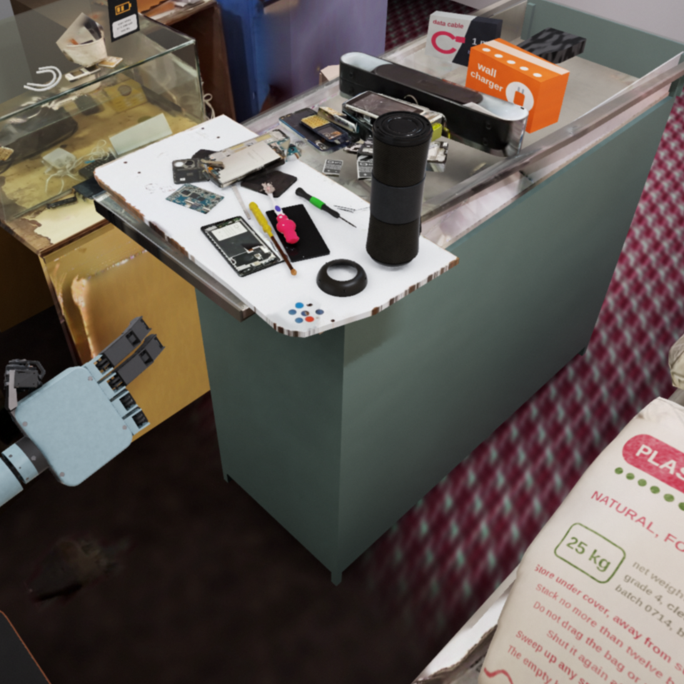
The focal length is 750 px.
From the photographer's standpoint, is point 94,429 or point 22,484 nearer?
point 94,429

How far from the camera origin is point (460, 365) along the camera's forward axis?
6.102ft

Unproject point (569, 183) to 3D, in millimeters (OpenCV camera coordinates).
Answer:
(532, -372, 1763)

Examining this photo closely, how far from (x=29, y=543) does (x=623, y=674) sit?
162.7 centimetres

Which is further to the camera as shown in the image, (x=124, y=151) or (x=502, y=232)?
(x=124, y=151)

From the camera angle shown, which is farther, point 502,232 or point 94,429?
point 502,232

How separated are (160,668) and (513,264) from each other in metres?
1.315

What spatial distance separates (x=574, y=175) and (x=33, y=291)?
1.928 metres

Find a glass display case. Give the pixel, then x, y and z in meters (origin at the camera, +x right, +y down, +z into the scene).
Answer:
[138, 110], at (-0.539, -0.612, 1.954)

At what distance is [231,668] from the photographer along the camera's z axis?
73.91 inches

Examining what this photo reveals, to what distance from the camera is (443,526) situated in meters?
2.176

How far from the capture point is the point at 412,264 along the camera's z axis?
123.8cm

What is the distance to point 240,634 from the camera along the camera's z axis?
1938 millimetres

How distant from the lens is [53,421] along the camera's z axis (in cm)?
79.2

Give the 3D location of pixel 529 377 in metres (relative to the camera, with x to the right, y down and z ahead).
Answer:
(0.578, 0.109, 2.336)

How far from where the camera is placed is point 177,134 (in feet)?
4.993

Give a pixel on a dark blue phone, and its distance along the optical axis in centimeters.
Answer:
(292, 126), 155.5 centimeters

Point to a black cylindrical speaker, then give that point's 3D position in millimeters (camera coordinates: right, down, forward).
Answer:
(386, 241), at (71, -159, 1182)

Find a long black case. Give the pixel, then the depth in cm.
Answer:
(492, 123), 146.3 cm

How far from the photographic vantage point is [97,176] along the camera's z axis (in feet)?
4.618

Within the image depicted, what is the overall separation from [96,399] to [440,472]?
1.506 m
